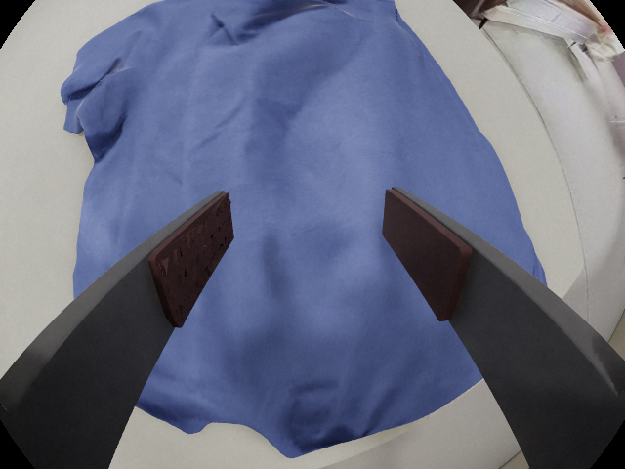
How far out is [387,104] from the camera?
5.63 inches

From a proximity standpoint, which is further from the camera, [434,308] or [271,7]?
[271,7]

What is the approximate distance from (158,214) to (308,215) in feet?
0.325

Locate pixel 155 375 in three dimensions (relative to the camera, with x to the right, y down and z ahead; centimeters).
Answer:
(-11.7, 10.5, 14.0)

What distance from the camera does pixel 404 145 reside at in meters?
0.139

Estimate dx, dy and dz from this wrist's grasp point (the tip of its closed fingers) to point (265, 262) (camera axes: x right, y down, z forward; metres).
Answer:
(-0.026, 0.024, 0.045)

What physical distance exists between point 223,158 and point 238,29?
0.116 meters

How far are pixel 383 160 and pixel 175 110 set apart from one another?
145 millimetres

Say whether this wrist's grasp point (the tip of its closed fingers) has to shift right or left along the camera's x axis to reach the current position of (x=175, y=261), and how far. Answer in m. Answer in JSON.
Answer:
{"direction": "left", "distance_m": 0.029}

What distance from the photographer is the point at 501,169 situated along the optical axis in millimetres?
163

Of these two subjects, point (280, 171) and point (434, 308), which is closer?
point (434, 308)

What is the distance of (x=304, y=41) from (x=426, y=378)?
0.840ft

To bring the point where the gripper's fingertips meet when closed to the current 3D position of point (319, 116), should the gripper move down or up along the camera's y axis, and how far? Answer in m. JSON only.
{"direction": "up", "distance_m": 0.072}

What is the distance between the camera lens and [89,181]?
144mm

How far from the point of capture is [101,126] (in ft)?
0.467

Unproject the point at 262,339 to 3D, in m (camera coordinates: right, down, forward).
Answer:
(-0.031, 0.066, 0.145)

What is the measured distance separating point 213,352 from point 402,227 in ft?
0.464

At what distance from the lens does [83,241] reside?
14.2 cm

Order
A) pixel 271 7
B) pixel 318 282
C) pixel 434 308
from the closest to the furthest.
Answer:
1. pixel 434 308
2. pixel 318 282
3. pixel 271 7

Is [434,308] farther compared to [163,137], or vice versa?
[163,137]

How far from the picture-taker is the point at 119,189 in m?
0.144

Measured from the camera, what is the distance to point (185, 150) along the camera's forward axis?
0.143 m

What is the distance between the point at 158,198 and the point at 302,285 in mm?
110

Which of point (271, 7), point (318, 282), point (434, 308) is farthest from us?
point (271, 7)

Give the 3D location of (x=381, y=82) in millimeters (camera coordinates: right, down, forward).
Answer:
(47, -104, 145)

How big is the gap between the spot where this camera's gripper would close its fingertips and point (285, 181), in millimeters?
62

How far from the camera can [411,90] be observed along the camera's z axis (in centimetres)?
15.1
